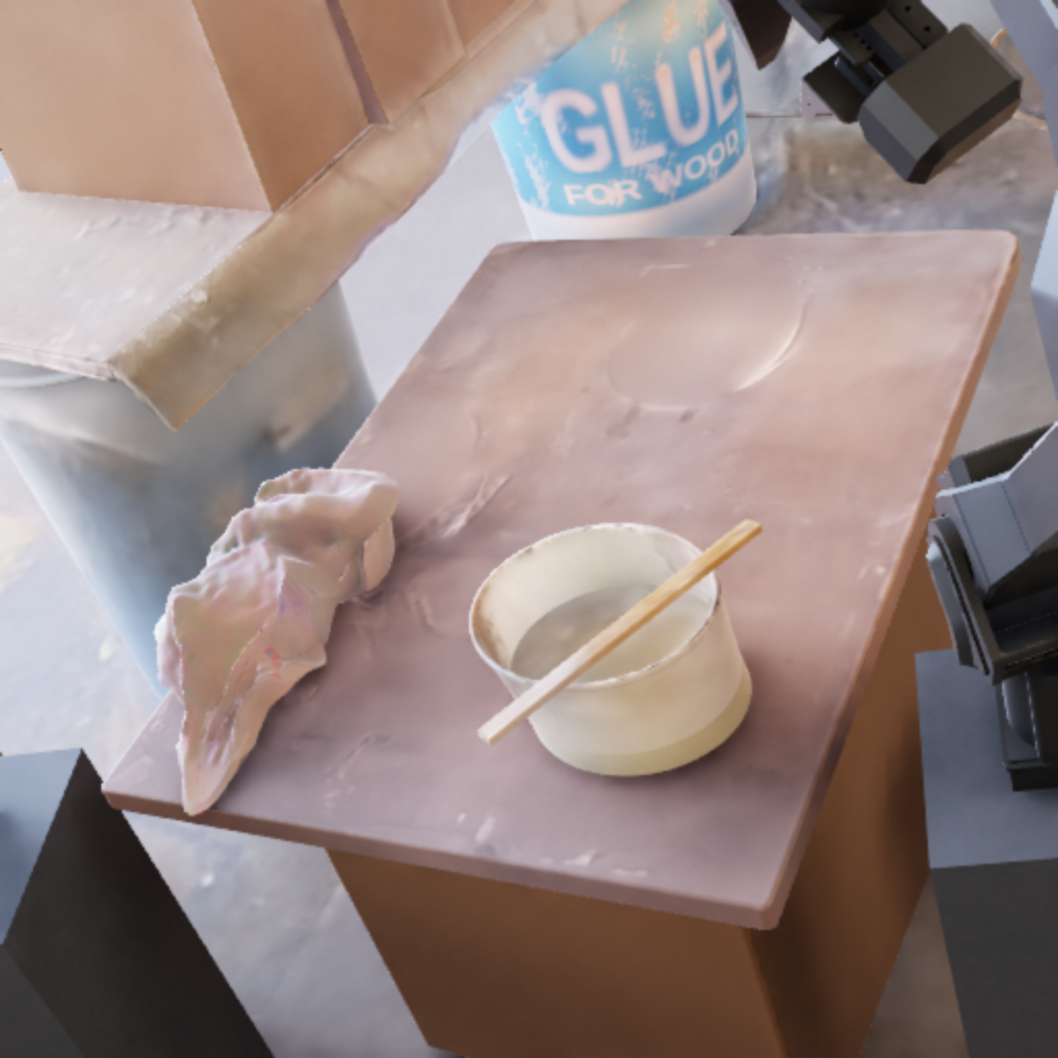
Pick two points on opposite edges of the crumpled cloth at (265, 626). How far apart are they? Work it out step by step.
Actual size ≈ 8.5 cm
Edge pixels: (199, 574), (316, 667)
Size in the image = √((316 − 199)² + (667 − 574)²) = 149 px
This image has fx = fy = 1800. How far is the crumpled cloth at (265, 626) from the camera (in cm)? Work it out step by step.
Depth = focal length × actual size / size in the image = 1800 × 8.5 / 149 = 102.7 cm
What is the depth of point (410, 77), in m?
1.407
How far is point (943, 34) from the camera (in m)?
0.755
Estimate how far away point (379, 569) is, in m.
1.081
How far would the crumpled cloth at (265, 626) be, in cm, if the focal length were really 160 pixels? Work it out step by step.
Depth = focal length × actual size / size in the image = 160 × 8.5 / 149 = 9.1 cm
